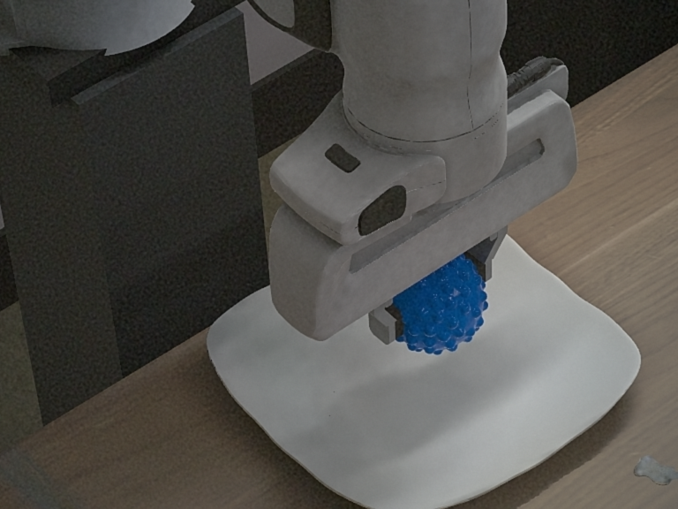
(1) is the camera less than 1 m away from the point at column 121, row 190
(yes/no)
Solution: No
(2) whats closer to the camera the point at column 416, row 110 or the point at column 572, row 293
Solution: The point at column 416, row 110
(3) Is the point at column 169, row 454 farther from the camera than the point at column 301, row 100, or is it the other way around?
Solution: The point at column 301, row 100
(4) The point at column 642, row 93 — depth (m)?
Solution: 1.76 m
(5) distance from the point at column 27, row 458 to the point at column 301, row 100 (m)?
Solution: 1.49 m
